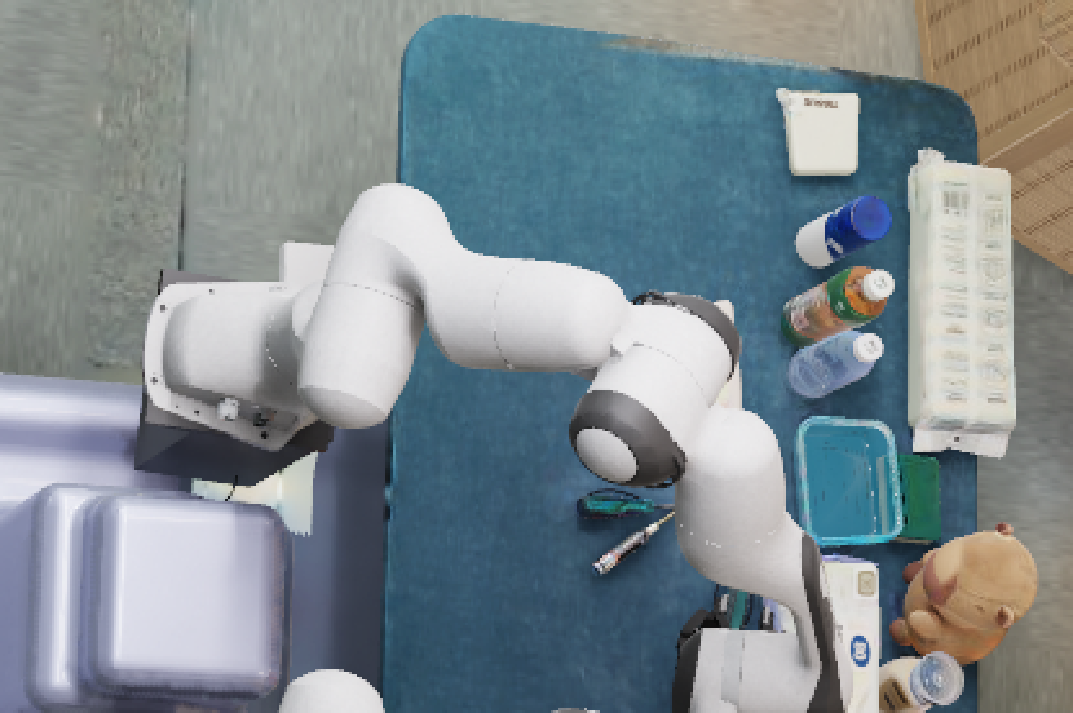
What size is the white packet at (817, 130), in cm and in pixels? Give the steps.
Physical size ≈ 9.7 cm
Edge pixels: (817, 93), (817, 175)
Size in pixels = 175 - 93 = 82 px
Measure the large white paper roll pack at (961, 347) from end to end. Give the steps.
Physical size ≈ 33.4 cm
Edge pixels: (961, 163), (961, 452)
Size in pixels = 452 - 163 = 289 px
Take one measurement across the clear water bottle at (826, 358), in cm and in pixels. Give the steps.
Physical size ≈ 5.5 cm
Edge pixels: (819, 342), (840, 387)
Size in pixels = √((840 - 819)² + (387 - 342)²) = 50 px
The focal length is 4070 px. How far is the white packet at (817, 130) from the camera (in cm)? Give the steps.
Distance = focal length × physical size / size in pixels = 4070 × 9.7 / 82 = 481.5 cm
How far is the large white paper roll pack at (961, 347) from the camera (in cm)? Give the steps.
Distance = focal length × physical size / size in pixels = 4070 × 33.4 / 289 = 470.4 cm
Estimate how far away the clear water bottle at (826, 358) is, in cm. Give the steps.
Distance = focal length × physical size / size in pixels = 4070 × 5.5 / 50 = 447.7 cm
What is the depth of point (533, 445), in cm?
450.7
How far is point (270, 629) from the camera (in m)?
4.325
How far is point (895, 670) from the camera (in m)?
4.512
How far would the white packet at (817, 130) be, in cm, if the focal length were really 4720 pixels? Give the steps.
Distance = focal length × physical size / size in pixels = 4720 × 9.7 / 82 = 558.3 cm
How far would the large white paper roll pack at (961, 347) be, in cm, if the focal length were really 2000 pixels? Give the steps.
Distance = focal length × physical size / size in pixels = 2000 × 33.4 / 289 = 231.1 cm
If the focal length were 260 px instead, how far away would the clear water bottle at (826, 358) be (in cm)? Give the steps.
Distance = focal length × physical size / size in pixels = 260 × 5.5 / 50 = 28.6 cm
